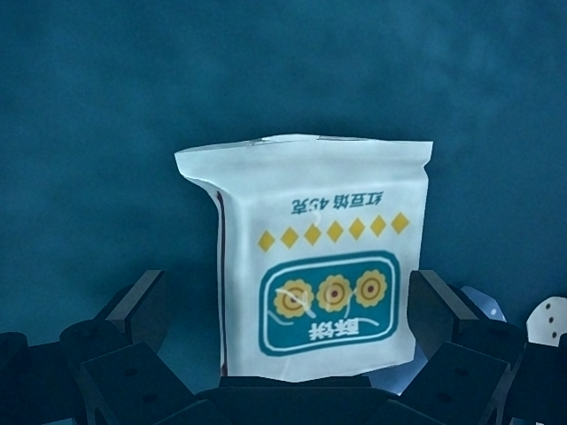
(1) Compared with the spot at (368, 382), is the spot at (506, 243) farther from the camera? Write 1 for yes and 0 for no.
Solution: 1
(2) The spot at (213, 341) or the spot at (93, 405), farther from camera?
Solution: The spot at (213, 341)
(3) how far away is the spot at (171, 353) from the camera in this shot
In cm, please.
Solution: 16.2 cm
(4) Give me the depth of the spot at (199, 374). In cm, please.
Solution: 16.8 cm
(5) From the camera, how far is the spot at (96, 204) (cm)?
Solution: 14.1 cm
